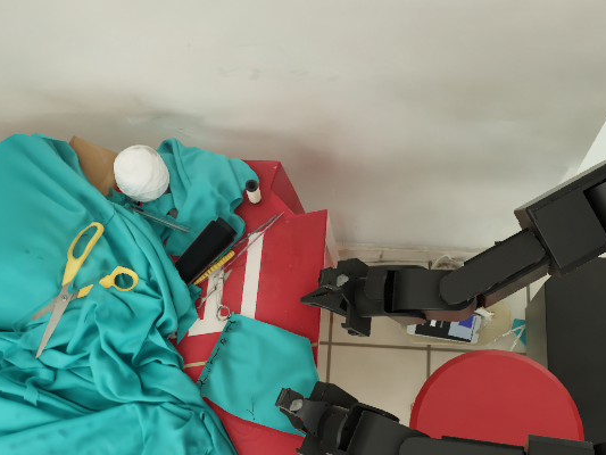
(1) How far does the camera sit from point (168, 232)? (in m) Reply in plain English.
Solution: Looks like 1.31 meters.
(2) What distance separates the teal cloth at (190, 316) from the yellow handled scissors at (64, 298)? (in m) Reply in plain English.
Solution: It's about 0.19 meters.
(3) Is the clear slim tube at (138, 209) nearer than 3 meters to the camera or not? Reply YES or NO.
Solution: YES
